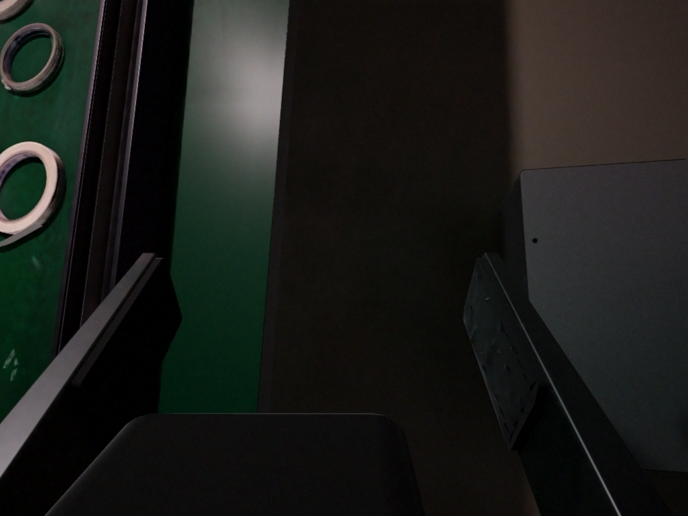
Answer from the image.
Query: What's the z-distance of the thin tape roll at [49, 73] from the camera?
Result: around 46.1 centimetres
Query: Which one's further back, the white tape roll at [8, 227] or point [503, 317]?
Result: the white tape roll at [8, 227]
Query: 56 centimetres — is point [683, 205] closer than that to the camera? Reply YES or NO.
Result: NO
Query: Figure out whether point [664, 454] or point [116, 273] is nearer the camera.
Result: point [116, 273]
